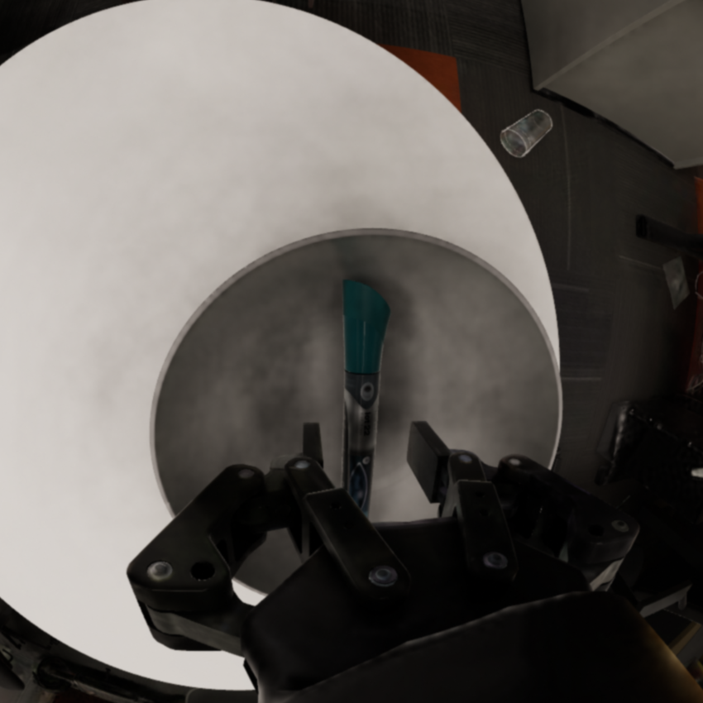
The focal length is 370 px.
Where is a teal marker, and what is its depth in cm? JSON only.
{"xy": [361, 456], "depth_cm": 16.7}
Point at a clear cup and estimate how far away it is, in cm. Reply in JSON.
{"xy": [528, 137], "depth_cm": 72.4}
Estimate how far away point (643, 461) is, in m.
0.802
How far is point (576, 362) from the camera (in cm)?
96.3
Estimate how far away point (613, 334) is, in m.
0.944
